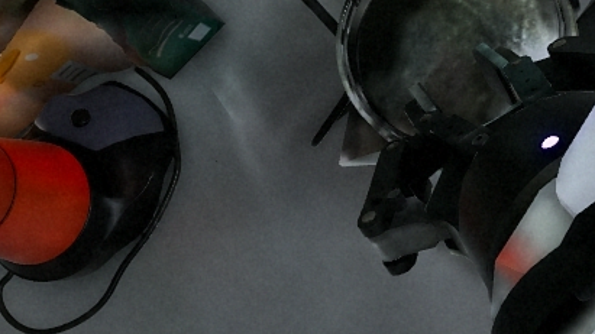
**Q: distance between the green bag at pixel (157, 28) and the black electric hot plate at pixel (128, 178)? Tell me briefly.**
4.9 inches

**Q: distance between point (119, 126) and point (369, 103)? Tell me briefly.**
13.4 inches

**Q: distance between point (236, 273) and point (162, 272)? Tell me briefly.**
2.5 inches

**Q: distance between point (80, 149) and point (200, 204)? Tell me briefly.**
4.1 inches

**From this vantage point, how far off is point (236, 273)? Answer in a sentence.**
It's 26.3 inches away.

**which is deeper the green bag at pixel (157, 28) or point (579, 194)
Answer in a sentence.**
The green bag at pixel (157, 28) is deeper.

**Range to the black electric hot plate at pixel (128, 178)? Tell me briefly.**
Somewhere near 26.6 inches.

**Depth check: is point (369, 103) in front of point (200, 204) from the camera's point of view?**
Yes

